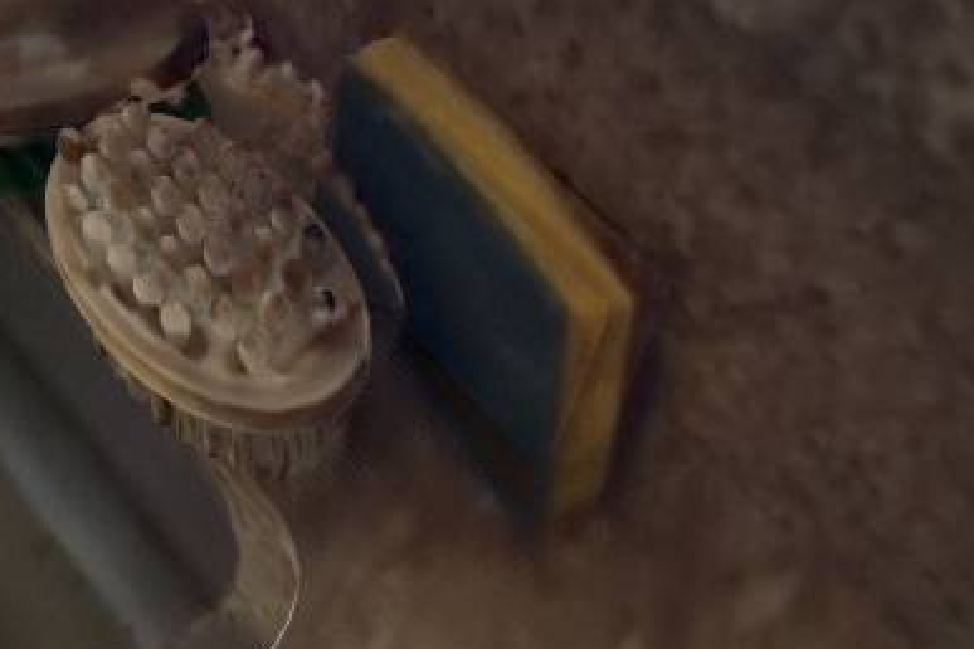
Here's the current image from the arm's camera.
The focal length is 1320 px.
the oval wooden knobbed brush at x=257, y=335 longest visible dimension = 10.6 cm
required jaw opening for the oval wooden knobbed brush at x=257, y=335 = 6.8 cm
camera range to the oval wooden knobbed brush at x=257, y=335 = 30.5 cm
